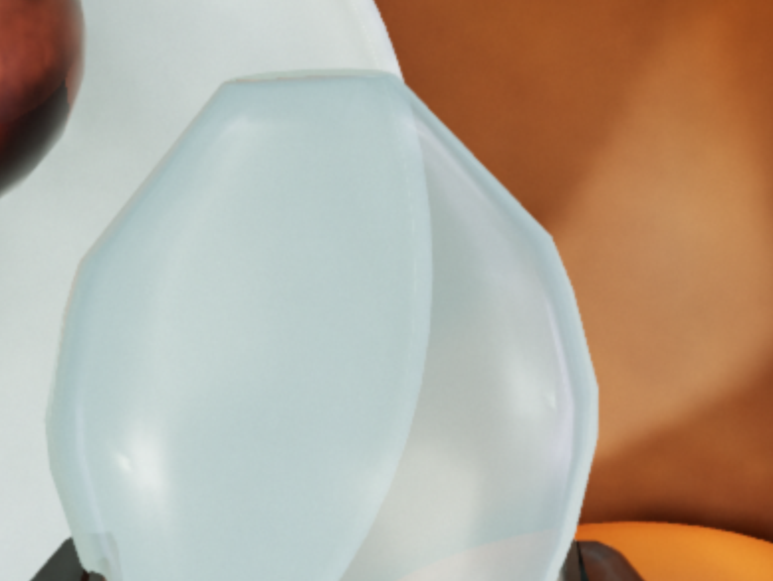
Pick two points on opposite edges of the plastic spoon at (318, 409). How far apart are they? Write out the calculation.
Actual size ≈ 3.5 cm
Endpoints: (45, 409), (598, 409)
Size in the image = 598 - 45 = 553 px
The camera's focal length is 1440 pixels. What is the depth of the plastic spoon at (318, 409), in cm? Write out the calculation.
Distance = focal length · actual size / size in the image = 1440 · 3.5 / 553 = 9.1 cm
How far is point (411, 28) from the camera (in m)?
0.212
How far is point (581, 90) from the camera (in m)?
0.217
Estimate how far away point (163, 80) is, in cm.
19.8
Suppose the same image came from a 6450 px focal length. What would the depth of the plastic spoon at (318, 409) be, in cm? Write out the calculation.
Distance = focal length · actual size / size in the image = 6450 · 3.5 / 553 = 40.8 cm
